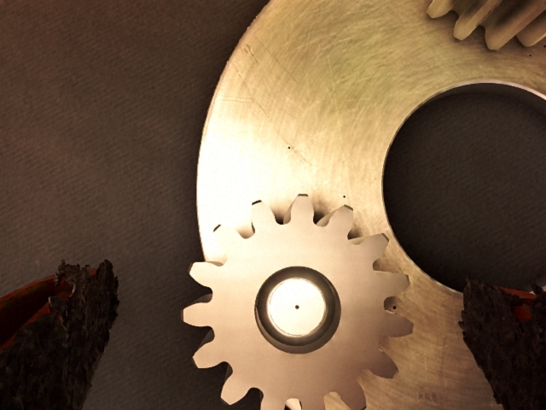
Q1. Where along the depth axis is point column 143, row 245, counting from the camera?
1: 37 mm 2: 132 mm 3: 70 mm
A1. 2

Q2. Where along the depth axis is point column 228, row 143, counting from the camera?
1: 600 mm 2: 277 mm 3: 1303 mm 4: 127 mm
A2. 4

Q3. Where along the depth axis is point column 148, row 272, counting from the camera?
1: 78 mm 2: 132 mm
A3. 2

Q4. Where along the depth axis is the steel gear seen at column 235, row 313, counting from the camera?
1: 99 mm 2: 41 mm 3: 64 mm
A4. 1

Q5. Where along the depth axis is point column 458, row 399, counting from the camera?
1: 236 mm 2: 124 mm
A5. 2

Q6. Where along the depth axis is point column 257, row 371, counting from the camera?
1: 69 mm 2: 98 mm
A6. 2

